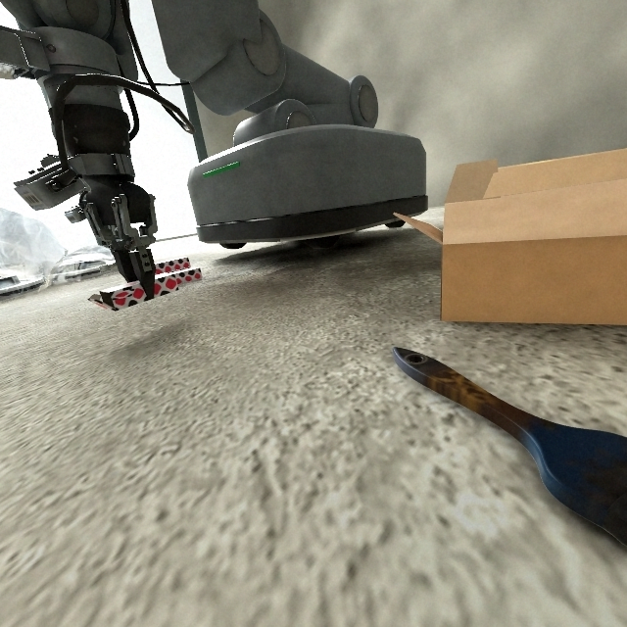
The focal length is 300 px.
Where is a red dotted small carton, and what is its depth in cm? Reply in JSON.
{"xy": [132, 296], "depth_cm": 35.5}
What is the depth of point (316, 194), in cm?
59.5
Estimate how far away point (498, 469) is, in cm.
13.1
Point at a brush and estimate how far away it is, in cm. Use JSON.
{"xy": [576, 457], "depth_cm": 11.9}
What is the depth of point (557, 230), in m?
0.22
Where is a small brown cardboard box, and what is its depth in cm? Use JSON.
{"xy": [551, 216], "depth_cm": 19.6}
